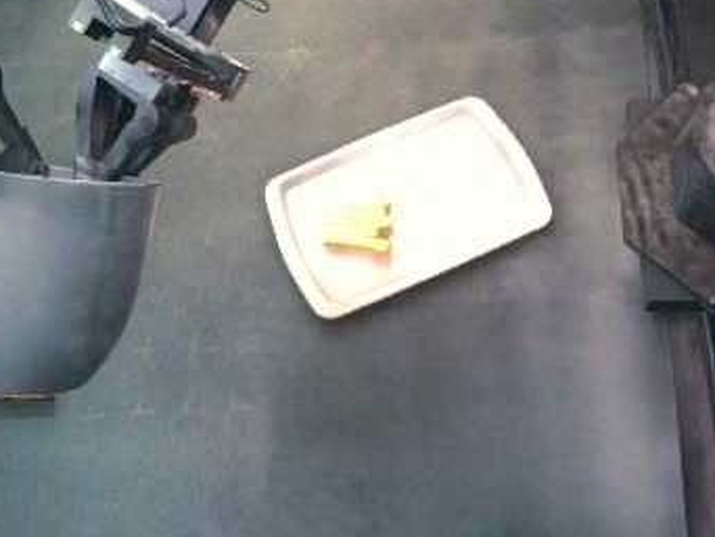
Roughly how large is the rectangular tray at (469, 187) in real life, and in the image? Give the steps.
Real size ≈ 22.4 cm
Opposite edges: (284, 257), (524, 152)
Size in pixels = √((524 - 284)² + (257 - 152)²) = 262 px
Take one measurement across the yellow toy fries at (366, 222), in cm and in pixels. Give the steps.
Real size ≈ 5.9 cm
Opposite edges: (324, 219), (392, 225)
Size in pixels = √((392 - 324)² + (225 - 219)²) = 68 px
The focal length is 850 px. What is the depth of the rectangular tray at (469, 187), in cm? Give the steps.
Depth = focal length · real size / size in pixels = 850 · 22.4 / 262 = 72.7 cm
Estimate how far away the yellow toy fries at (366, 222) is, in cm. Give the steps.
Depth = focal length · real size / size in pixels = 850 · 5.9 / 68 = 73.8 cm
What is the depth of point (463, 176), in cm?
73.5
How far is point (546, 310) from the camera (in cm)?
67.3
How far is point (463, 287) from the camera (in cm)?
69.1
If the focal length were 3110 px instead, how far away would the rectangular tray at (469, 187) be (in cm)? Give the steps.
Depth = focal length · real size / size in pixels = 3110 · 22.4 / 262 = 265.9 cm
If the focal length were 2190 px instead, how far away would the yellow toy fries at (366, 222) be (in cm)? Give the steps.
Depth = focal length · real size / size in pixels = 2190 · 5.9 / 68 = 190.0 cm
